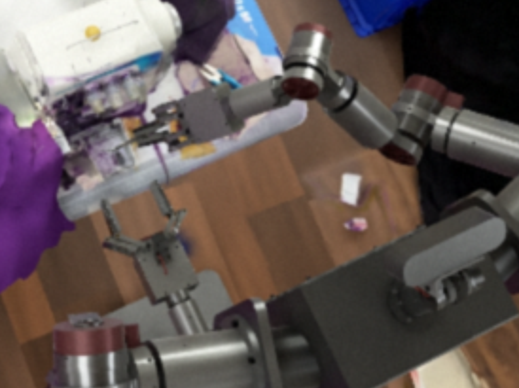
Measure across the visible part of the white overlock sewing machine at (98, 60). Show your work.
True size ≈ 28.7 cm
Edge pixels: (24, 94), (173, 27)
Size in the image = √((173 - 24)² + (94 - 27)²) = 163 px
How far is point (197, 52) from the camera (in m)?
2.40
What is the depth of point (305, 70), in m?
1.99
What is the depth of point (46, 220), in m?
2.22
